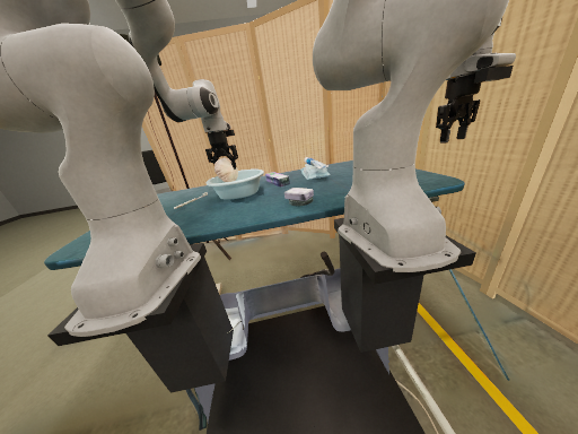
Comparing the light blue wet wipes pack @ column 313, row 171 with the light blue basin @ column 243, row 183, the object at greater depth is the light blue wet wipes pack.
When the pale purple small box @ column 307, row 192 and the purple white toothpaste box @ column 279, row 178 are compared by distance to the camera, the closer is the pale purple small box.
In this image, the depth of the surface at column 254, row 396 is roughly 65 cm.
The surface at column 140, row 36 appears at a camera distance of 50 cm.
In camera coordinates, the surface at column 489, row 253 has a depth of 102 cm.
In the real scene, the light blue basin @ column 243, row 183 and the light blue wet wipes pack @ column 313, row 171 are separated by 37 cm, point to point.
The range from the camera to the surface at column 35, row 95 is 24 cm.
